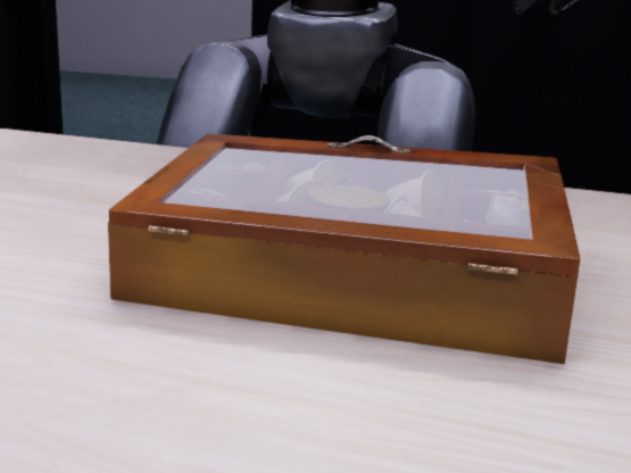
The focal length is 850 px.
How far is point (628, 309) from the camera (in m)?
0.508
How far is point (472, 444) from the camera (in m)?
0.381
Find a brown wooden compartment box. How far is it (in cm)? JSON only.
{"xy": [438, 280], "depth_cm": 45.3}
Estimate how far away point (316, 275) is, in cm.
47.4
